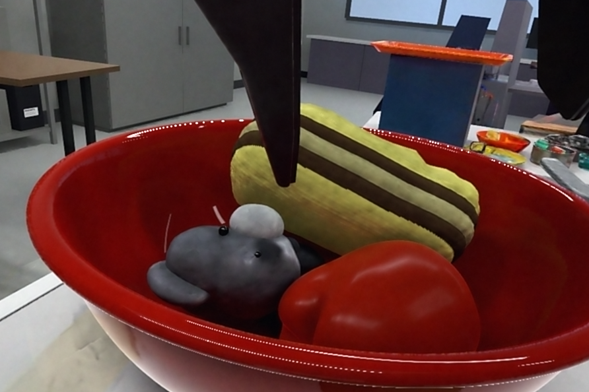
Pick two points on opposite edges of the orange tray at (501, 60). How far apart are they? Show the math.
Real size ~ 37.1 cm
Edge pixels: (372, 45), (508, 60)
Size in the image = sqrt((508 - 372)**2 + (60 - 45)**2) = 137 px
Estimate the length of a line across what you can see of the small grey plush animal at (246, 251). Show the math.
Real size ~ 3.8 cm
Edge pixels: (204, 317), (273, 209)
Size in the image = sqrt((273 - 204)**2 + (317 - 209)**2) = 128 px
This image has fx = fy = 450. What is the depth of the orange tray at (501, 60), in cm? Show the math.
Depth = focal length * real size / size in the image = 450 * 37.1 / 137 = 121.9 cm
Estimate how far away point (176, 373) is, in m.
0.082
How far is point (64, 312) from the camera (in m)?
0.148
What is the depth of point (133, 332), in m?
0.082
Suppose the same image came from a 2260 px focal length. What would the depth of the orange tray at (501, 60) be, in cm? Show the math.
Depth = focal length * real size / size in the image = 2260 * 37.1 / 137 = 612.0 cm
